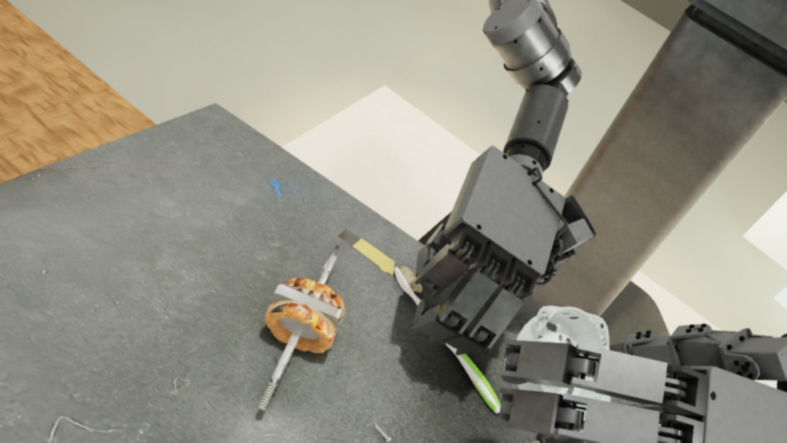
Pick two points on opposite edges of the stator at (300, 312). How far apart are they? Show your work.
Actual span ≈ 6.8 cm
Edge pixels: (272, 301), (338, 327)
Span in the image = √((338 − 272)² + (327 − 301)²) = 71 px
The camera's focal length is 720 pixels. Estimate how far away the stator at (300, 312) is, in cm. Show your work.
Distance = focal length × actual span / span in the image = 720 × 6.8 / 71 = 69.0 cm
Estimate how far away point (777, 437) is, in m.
0.467
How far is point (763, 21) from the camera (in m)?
0.722
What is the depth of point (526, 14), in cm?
75.0
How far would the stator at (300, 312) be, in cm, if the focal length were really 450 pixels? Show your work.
Distance = focal length × actual span / span in the image = 450 × 6.8 / 71 = 43.1 cm
